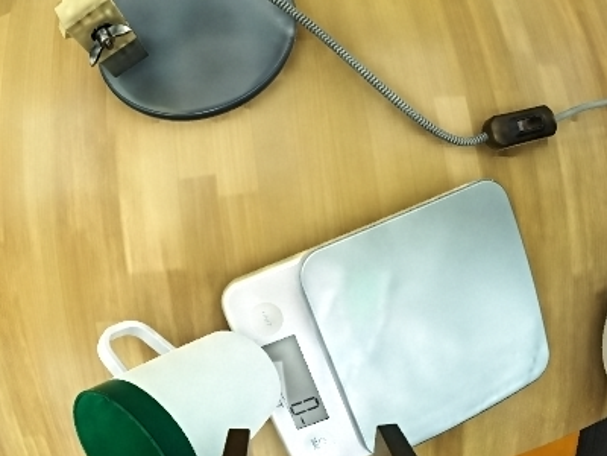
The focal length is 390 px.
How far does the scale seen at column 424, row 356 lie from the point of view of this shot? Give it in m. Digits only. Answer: 0.230
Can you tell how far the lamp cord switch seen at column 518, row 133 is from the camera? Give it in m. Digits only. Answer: 0.245
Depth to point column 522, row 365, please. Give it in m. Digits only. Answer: 0.234
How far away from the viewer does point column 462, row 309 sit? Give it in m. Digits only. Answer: 0.232
